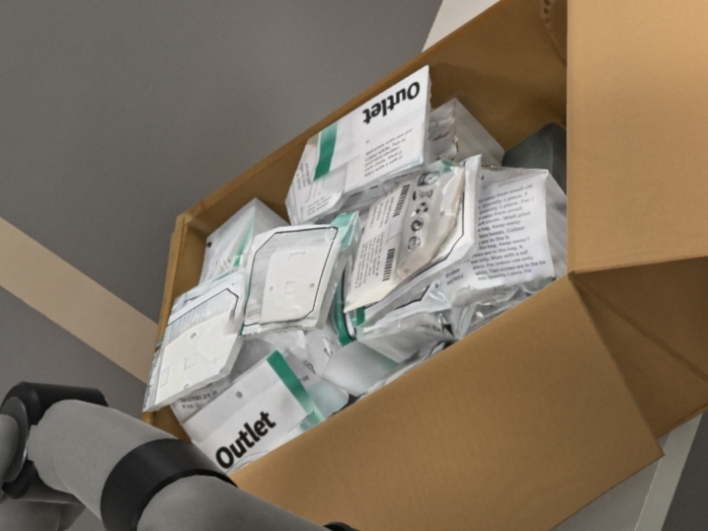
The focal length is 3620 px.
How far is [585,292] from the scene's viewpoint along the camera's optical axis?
108.67 inches

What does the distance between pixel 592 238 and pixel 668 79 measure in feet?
0.508

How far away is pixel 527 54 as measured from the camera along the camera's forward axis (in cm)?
306.4

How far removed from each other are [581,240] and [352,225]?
0.312m

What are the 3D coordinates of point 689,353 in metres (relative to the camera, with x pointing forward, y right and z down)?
(2.823, 0.262, 0.069)

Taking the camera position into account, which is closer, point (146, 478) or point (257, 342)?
point (146, 478)

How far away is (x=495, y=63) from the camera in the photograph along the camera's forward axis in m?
3.075

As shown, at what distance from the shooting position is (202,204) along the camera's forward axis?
10.626 feet

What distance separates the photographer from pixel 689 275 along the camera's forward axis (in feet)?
9.453

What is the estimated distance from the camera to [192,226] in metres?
3.246

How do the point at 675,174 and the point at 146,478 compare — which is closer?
the point at 146,478

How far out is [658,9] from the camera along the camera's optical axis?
287.5 centimetres

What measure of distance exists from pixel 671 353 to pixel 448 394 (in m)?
0.176

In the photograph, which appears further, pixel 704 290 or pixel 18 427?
pixel 704 290

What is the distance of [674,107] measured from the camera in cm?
281.4

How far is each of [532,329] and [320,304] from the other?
0.280 metres

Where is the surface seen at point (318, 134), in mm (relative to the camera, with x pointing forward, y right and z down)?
(3146, -31, -114)
